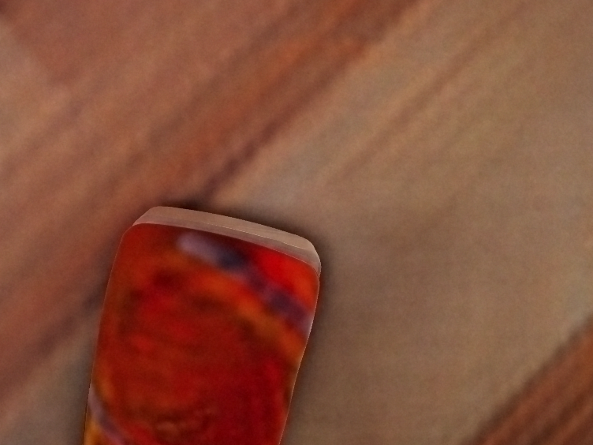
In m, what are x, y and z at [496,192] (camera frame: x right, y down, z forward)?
(0.035, -0.005, 0.160)

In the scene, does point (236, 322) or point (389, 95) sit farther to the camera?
point (389, 95)

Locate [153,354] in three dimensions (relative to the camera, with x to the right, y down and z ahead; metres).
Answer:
(-0.020, 0.018, 0.128)

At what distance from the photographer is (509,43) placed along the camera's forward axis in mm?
162

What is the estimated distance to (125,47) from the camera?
0.158 meters

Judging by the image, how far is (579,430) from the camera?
0.159m

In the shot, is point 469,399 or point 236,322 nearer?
point 236,322

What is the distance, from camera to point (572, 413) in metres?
0.159

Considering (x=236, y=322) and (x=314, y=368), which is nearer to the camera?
(x=236, y=322)

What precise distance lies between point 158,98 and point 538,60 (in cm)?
6.6

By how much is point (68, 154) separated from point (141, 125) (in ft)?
0.043

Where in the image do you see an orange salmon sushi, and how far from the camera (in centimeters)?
(221, 373), 12.8 centimeters

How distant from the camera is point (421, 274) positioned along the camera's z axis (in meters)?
0.159

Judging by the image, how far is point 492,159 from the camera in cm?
16.1

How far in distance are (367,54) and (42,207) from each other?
0.201ft

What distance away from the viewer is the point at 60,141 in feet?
0.514

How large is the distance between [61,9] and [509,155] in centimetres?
8.1

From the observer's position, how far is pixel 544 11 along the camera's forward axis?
0.533 ft
